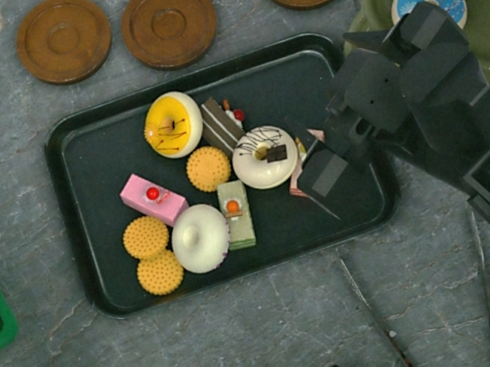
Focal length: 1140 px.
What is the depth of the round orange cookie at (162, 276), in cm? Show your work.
Real size: about 4.1 cm
Edge pixels: (154, 257), (169, 293)
Apparent size = sqrt((169 - 154)^2 + (293 - 257)^2) = 39 px
Depth = focal length * real size / apparent size = 1140 * 4.1 / 39 = 119.8 cm
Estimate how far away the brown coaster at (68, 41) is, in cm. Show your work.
Real size: about 11.1 cm
Edge pixels: (30, 74), (98, 6)
Apparent size = sqrt((98 - 30)^2 + (74 - 6)^2) = 96 px
Depth = focal length * real size / apparent size = 1140 * 11.1 / 96 = 131.8 cm
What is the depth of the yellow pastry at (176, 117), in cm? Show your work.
Real size: about 7.0 cm
Edge pixels: (164, 155), (184, 94)
Apparent size = sqrt((184 - 164)^2 + (155 - 94)^2) = 64 px
Depth = focal length * real size / apparent size = 1140 * 7.0 / 64 = 124.7 cm
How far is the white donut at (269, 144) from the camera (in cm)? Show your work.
Real size: about 6.8 cm
Edge pixels: (241, 181), (288, 134)
Apparent size = sqrt((288 - 241)^2 + (181 - 134)^2) = 66 px
Depth = focal length * real size / apparent size = 1140 * 6.8 / 66 = 117.5 cm
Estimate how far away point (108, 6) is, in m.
1.32
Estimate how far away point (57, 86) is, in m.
1.30
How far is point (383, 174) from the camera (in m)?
1.20
